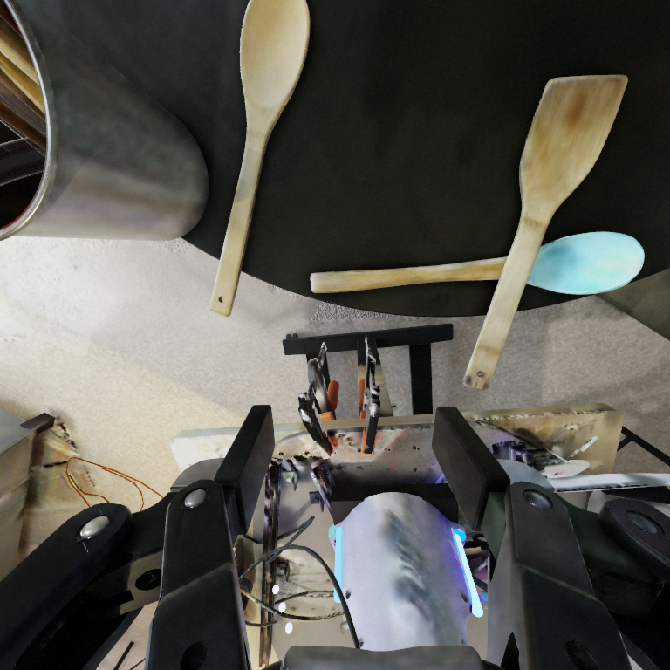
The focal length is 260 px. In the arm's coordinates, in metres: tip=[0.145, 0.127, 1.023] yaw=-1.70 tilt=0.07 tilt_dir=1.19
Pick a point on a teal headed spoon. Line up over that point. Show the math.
Teal headed spoon: pixel (606, 256)
Going straight down, the gripper lands at: (353, 274)
Offset right in the picture: about 0.238 m
Offset up in the picture: about 0.067 m
Picture right, in the arm's axes = (cos(yaw), sin(yaw)) = (cos(-1.70), sin(-1.70)) = (-0.129, -0.992)
Picture up, in the arm's axes = (-sin(yaw), cos(yaw)) = (0.992, -0.129)
Move = offset right * picture right + offset up * picture up = 0.238 * (-0.129, -0.992) + 0.067 * (0.992, -0.129) = (0.036, -0.245) m
Goal = tip + move = (0.145, 0.127) + (0.036, -0.245) = (0.181, -0.118) m
Distance to move = sqrt(0.036^2 + (-0.245)^2) = 0.248 m
Already lined up (within 0.02 m)? 0.248 >= 0.02, so no
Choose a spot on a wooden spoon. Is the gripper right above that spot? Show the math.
Wooden spoon: pixel (263, 73)
Going straight down, the gripper lands at: (353, 274)
Offset right in the picture: about -0.087 m
Offset up in the picture: about 0.230 m
Picture right, in the arm's axes = (cos(yaw), sin(yaw)) = (cos(-1.70), sin(-1.70)) = (-0.129, -0.992)
Picture up, in the arm's axes = (-sin(yaw), cos(yaw)) = (0.992, -0.129)
Move = offset right * picture right + offset up * picture up = -0.087 * (-0.129, -0.992) + 0.230 * (0.992, -0.129) = (0.239, 0.057) m
Goal = tip + move = (0.145, 0.127) + (0.239, 0.057) = (0.384, 0.184) m
Distance to move = sqrt(0.239^2 + 0.057^2) = 0.246 m
Lined up (within 0.02 m)? 0.246 >= 0.02, so no
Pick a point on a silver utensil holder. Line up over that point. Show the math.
Silver utensil holder: pixel (134, 171)
Going straight down, the gripper lands at: (353, 274)
Offset right in the picture: about -0.156 m
Offset up in the picture: about 0.125 m
Picture right, in the arm's axes = (cos(yaw), sin(yaw)) = (cos(-1.70), sin(-1.70)) = (-0.129, -0.992)
Picture up, in the arm's axes = (-sin(yaw), cos(yaw)) = (0.992, -0.129)
Move = offset right * picture right + offset up * picture up = -0.156 * (-0.129, -0.992) + 0.125 * (0.992, -0.129) = (0.144, 0.139) m
Goal = tip + move = (0.145, 0.127) + (0.144, 0.139) = (0.289, 0.266) m
Distance to move = sqrt(0.144^2 + 0.139^2) = 0.200 m
Already lined up (within 0.02 m)? 0.200 >= 0.02, so no
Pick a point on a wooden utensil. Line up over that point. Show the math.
Wooden utensil: pixel (552, 175)
Going straight down, the gripper lands at: (353, 274)
Offset right in the picture: about 0.181 m
Offset up in the picture: about 0.138 m
Picture right, in the arm's axes = (cos(yaw), sin(yaw)) = (cos(-1.70), sin(-1.70)) = (-0.129, -0.992)
Picture up, in the arm's axes = (-sin(yaw), cos(yaw)) = (0.992, -0.129)
Move = offset right * picture right + offset up * picture up = 0.181 * (-0.129, -0.992) + 0.138 * (0.992, -0.129) = (0.114, -0.197) m
Goal = tip + move = (0.145, 0.127) + (0.114, -0.197) = (0.259, -0.070) m
Distance to move = sqrt(0.114^2 + (-0.197)^2) = 0.228 m
Already lined up (within 0.02 m)? 0.228 >= 0.02, so no
